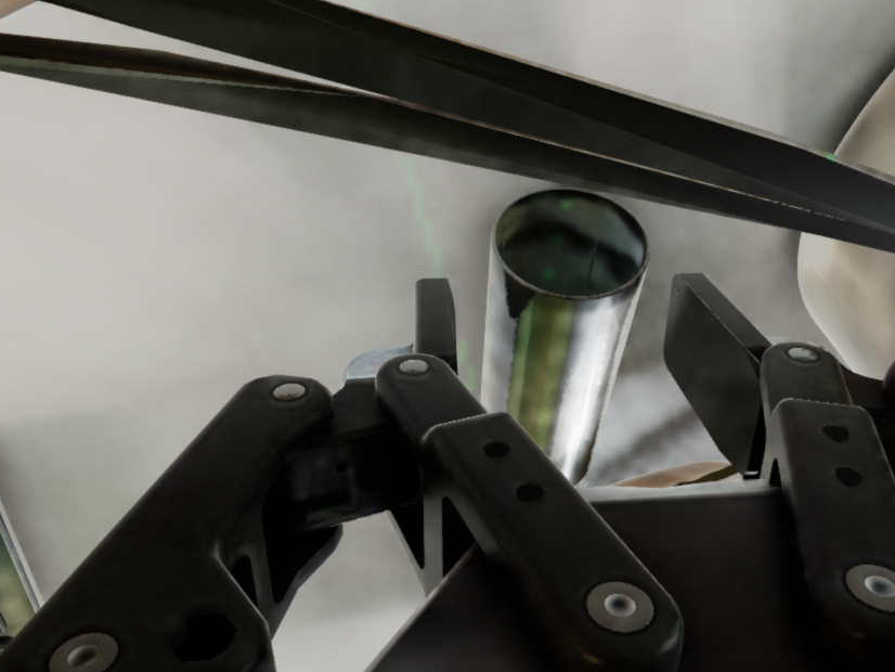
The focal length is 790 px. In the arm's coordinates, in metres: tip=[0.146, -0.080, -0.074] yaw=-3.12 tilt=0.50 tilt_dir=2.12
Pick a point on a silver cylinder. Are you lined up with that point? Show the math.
Silver cylinder: at (558, 247)
Where the gripper would land: (526, 255)
Error right in the picture ≈ 0.008 m
Error up in the picture ≈ 0.001 m
Picture right, in the arm's axes = (cos(yaw), sin(yaw)) = (cos(-3.12), sin(-3.12)) = (-1.000, -0.022)
Picture up, in the arm's axes = (-sin(yaw), cos(yaw)) = (0.022, -1.000)
Move = error right × picture right + error up × picture up = 0.008 × (-1.000, -0.022) + 0.001 × (0.022, -1.000) = (-0.008, -0.001) m
New position = tip + move = (0.146, -0.080) + (-0.008, -0.001) = (0.138, -0.081) m
Length of the move = √((-0.008)² + (-0.001)²) = 0.008 m
Lined up (within 0.02 m)? 0.008 < 0.02, so yes
